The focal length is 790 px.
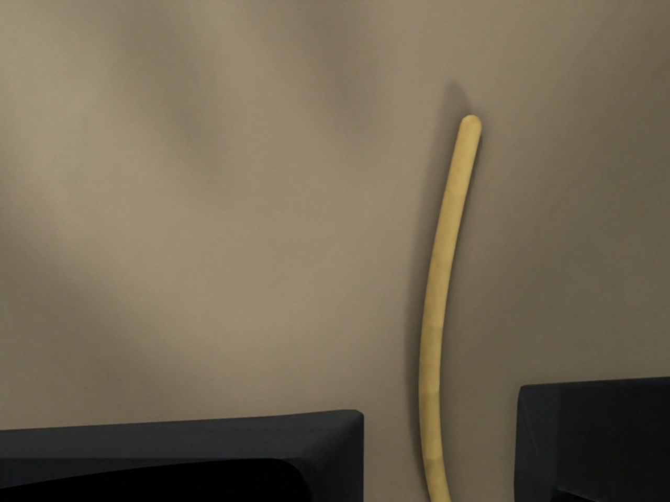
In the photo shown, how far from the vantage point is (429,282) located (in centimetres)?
10.7

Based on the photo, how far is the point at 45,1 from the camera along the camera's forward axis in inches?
4.02

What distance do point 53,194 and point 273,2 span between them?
0.128 ft

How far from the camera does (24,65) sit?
0.340 ft

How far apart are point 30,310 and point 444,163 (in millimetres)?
61

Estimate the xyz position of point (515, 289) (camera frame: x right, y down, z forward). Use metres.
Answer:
(0.025, 0.005, 0.110)

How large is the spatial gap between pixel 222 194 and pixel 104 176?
0.052 feet

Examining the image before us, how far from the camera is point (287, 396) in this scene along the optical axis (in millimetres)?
113

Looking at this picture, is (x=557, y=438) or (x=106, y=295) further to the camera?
(x=106, y=295)

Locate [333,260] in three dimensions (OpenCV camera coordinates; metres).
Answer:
(0.000, 0.001, 0.109)

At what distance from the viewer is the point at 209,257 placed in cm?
10.9

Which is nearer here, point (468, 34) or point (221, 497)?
point (221, 497)

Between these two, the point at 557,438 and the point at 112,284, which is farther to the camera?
the point at 112,284

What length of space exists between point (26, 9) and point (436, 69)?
54mm

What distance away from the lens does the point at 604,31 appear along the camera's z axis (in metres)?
0.104

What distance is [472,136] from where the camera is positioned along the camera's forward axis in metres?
0.103

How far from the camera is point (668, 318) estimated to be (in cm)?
11.2
